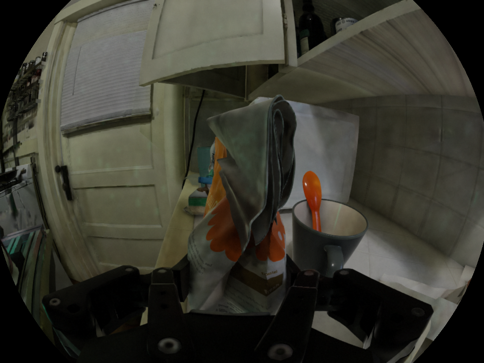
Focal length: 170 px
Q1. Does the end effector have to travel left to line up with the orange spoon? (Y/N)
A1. N

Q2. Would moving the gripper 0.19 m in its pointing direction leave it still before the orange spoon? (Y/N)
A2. N

